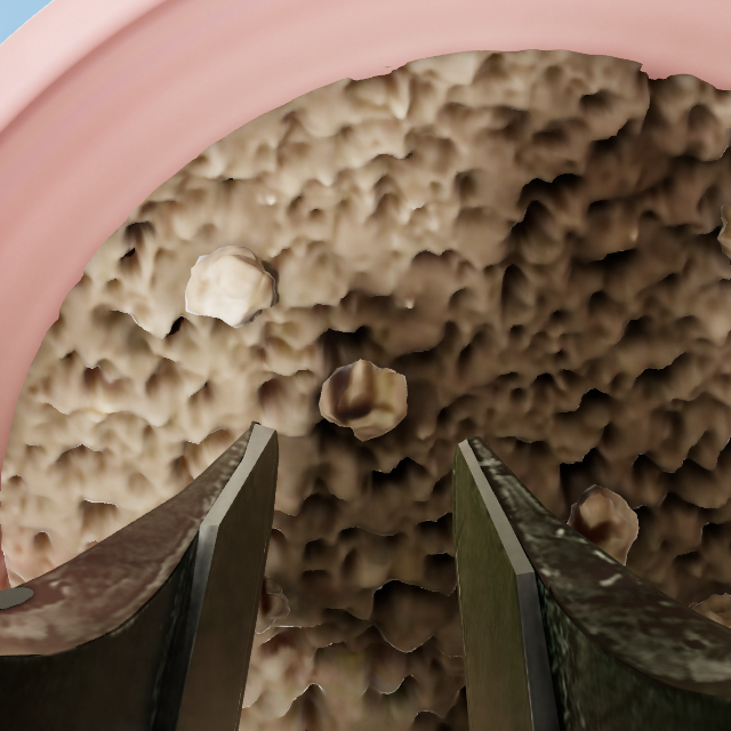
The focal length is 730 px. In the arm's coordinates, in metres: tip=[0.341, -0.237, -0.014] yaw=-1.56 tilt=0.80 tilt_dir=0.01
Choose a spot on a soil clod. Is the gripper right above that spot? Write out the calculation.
Soil clod: pixel (355, 402)
Where the gripper would land: (363, 406)
Gap right in the image ≈ -0.002 m
Gap up in the image ≈ 0.001 m
Image right, in the arm's axes = (cos(yaw), sin(yaw)) = (cos(-1.56), sin(-1.56)) = (0.011, -1.000)
Image up, in the arm's axes = (-sin(yaw), cos(yaw)) = (1.000, 0.011)
Move = gap right · image right + gap up · image up = -0.002 · (0.011, -1.000) + 0.001 · (1.000, 0.011) = (0.001, 0.002) m
New position = tip + move = (0.341, -0.237) + (0.001, 0.002) = (0.342, -0.235) m
Length of the move = √(0.001² + 0.002²) = 0.002 m
Lined up (within 0.02 m)? 0.002 < 0.02, so yes
